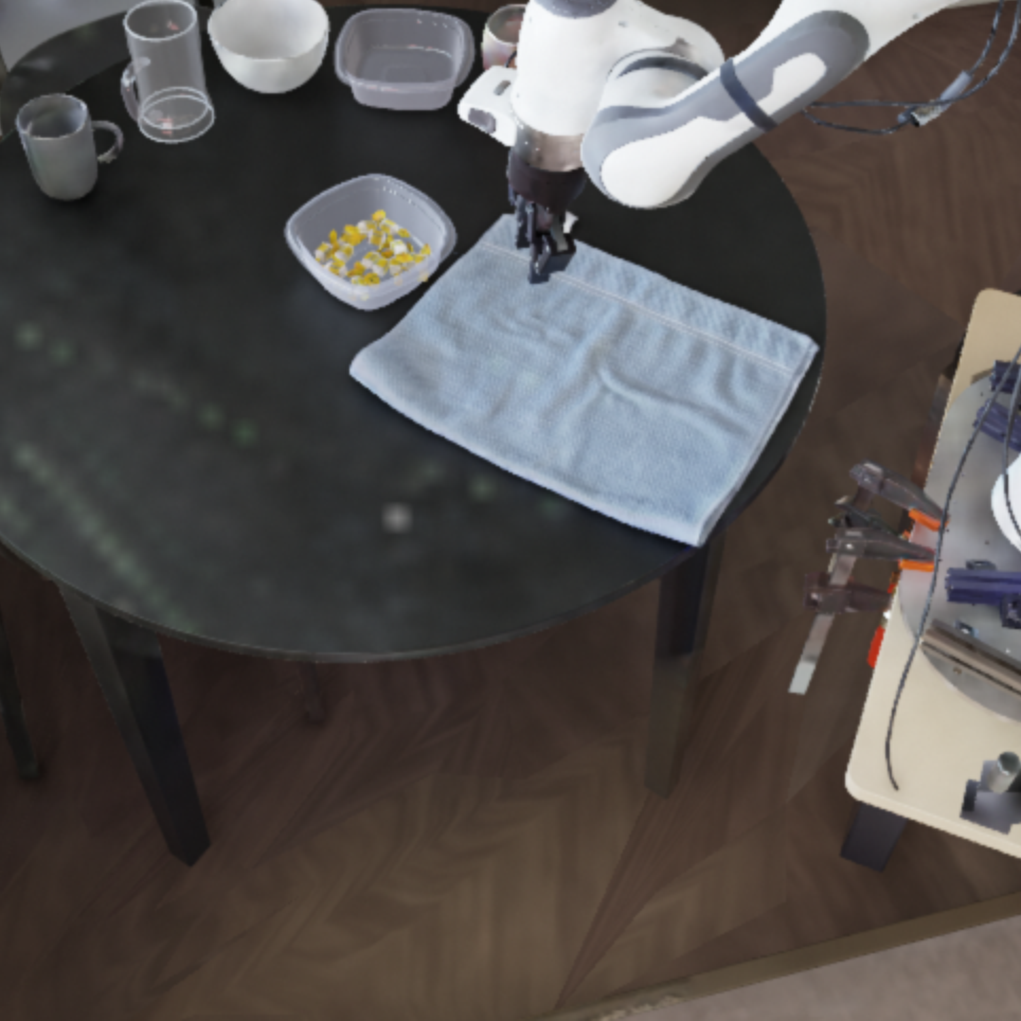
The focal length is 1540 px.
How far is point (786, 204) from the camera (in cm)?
190.2
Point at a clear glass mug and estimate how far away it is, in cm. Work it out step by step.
Location: (170, 115)
Endpoints: (149, 0), (175, 141)
Apparent size = sqrt((175 - 149)^2 + (141 - 0)^2) = 143 px
Real size ≈ 17.8 cm
Distance from the camera = focal length * real size / apparent size = 1540 * 17.8 / 143 = 191.7 cm
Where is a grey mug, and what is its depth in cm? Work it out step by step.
Location: (58, 130)
Endpoints: (19, 112), (97, 171)
Apparent size = sqrt((97 - 19)^2 + (171 - 112)^2) = 98 px
Real size ≈ 11.4 cm
Distance from the camera = focal length * real size / apparent size = 1540 * 11.4 / 98 = 179.1 cm
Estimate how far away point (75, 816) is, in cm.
212.5
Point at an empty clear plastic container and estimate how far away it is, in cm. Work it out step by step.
Location: (418, 45)
Endpoints: (335, 59), (474, 59)
Apparent size = 474 - 335 = 139 px
Real size ≈ 18.1 cm
Distance from the camera = focal length * real size / apparent size = 1540 * 18.1 / 139 = 200.5 cm
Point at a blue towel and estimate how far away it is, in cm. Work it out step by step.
Location: (611, 337)
Endpoints: (417, 301), (762, 449)
Apparent size = sqrt((762 - 417)^2 + (449 - 301)^2) = 375 px
Real size ≈ 42.7 cm
Distance from the camera = focal length * real size / apparent size = 1540 * 42.7 / 375 = 175.4 cm
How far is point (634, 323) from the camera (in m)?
1.75
